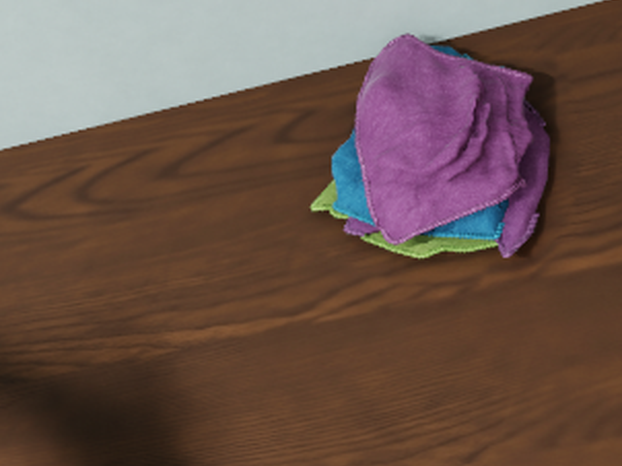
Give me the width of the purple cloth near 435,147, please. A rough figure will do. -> 0.2 m
